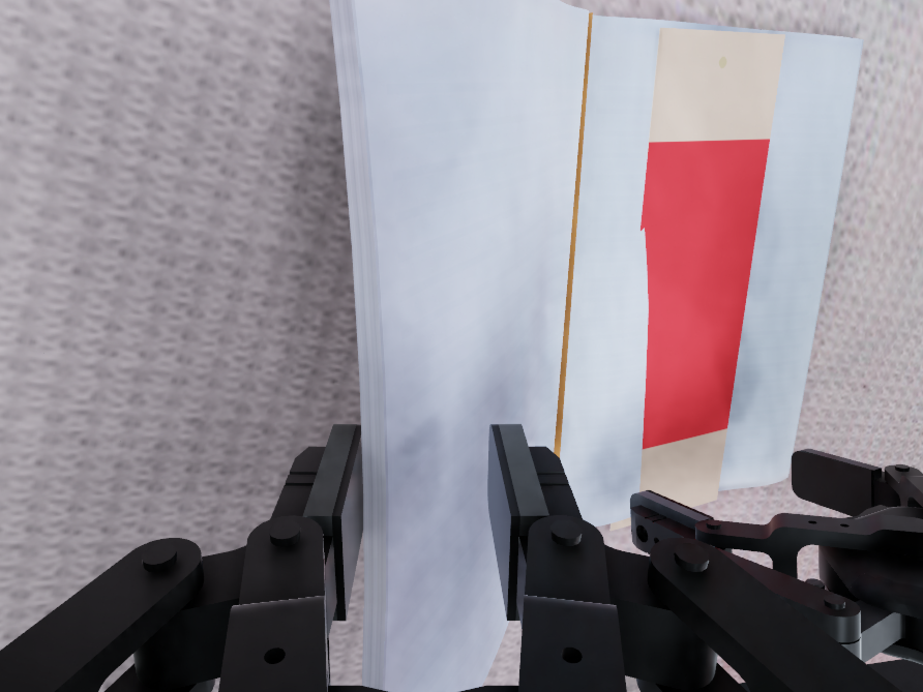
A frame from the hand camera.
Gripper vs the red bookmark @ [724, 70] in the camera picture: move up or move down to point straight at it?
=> up
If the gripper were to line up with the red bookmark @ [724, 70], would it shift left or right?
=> right
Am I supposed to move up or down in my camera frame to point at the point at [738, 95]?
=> up
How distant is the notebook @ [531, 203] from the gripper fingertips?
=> 3.5 inches
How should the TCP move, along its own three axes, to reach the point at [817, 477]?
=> right by 6.7 inches, down by 3.3 inches, forward by 5.4 inches
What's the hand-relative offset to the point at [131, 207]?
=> left by 3.4 inches, up by 1.8 inches, forward by 2.7 inches
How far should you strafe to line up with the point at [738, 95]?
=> right by 4.8 inches
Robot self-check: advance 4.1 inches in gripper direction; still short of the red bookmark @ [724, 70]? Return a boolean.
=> true
